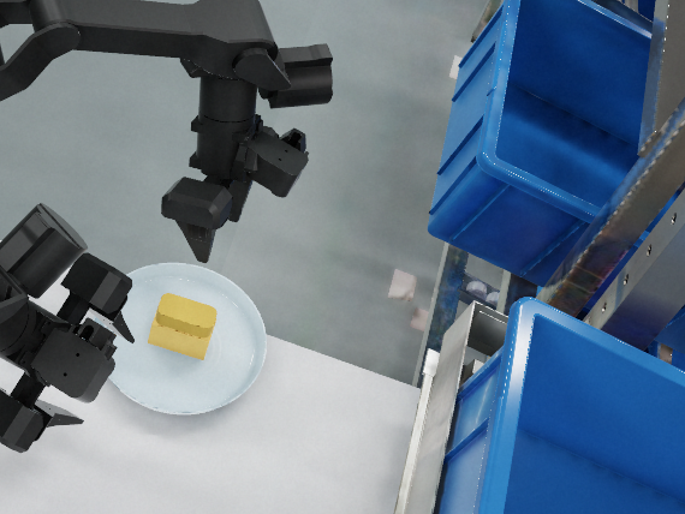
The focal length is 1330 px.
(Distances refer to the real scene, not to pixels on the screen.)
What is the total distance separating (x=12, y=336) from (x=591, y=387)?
0.53m

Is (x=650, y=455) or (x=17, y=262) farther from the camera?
(x=650, y=455)

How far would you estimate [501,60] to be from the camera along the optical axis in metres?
1.58

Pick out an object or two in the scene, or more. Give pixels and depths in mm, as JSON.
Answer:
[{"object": "yellow block", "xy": [186, 335], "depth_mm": 1361}]

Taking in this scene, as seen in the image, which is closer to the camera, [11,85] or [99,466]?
[11,85]

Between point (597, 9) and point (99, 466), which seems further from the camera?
point (597, 9)

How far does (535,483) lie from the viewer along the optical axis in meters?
1.28

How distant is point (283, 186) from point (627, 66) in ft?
2.15

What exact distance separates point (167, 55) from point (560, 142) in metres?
0.76

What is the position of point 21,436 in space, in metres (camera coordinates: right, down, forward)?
(-0.287, 0.161, 1.182)

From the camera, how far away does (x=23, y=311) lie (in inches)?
44.94

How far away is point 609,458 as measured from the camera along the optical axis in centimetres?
131.2

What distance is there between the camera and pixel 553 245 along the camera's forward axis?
5.201ft

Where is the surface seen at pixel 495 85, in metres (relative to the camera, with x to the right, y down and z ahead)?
(0.179, -0.201, 1.555)

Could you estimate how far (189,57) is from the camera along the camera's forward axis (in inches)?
48.42

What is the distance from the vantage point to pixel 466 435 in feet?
3.91

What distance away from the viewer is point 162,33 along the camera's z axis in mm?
1190

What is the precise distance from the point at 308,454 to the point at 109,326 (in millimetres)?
256
